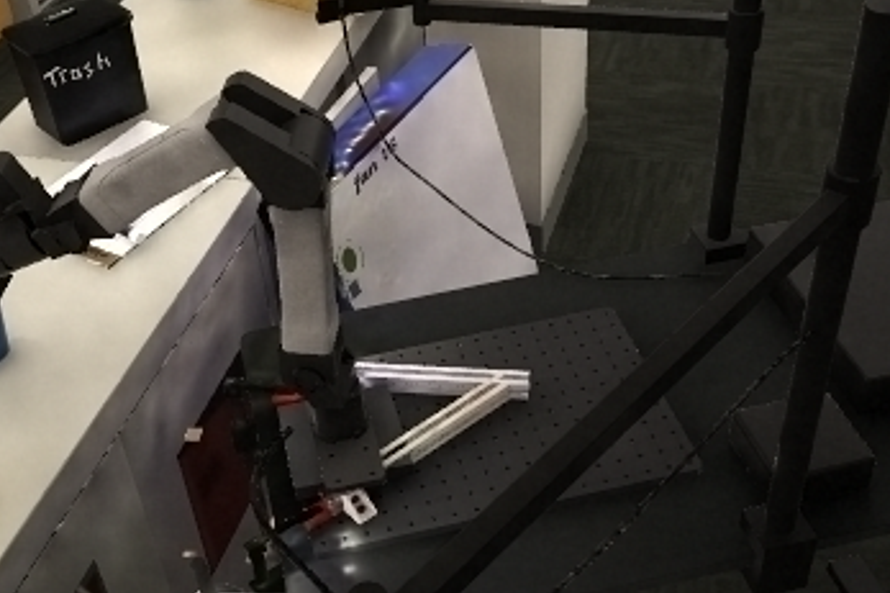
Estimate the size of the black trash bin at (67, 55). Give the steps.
Real size ≈ 19.6 cm
Edge pixels: (59, 5), (107, 128)
Size in pixels = √((107 − 59)² + (128 − 5)²) = 132 px
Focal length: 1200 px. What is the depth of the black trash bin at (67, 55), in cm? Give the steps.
Distance from the camera = focal length × real size ÷ size in pixels = 1200 × 19.6 ÷ 132 = 178.2 cm
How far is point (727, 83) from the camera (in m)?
1.509
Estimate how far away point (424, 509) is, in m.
1.363
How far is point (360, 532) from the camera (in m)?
1.346
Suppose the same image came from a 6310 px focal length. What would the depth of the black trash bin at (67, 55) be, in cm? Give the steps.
Distance from the camera = focal length × real size ÷ size in pixels = 6310 × 19.6 ÷ 132 = 936.9 cm
